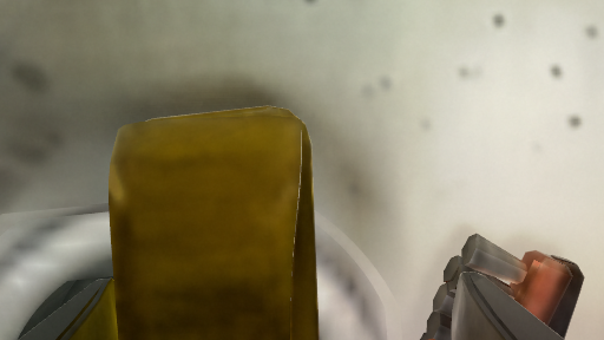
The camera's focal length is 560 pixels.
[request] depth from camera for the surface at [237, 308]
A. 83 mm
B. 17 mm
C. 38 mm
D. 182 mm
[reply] A. 83 mm
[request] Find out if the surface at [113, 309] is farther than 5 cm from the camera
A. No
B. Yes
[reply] B. Yes
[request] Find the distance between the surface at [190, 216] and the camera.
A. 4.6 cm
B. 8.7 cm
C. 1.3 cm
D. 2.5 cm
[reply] B. 8.7 cm
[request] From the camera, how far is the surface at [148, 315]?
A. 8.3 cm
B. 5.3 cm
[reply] A. 8.3 cm
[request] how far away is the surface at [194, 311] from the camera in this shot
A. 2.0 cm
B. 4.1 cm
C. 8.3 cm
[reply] C. 8.3 cm
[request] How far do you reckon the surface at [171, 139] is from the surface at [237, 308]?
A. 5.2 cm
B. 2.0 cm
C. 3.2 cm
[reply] C. 3.2 cm
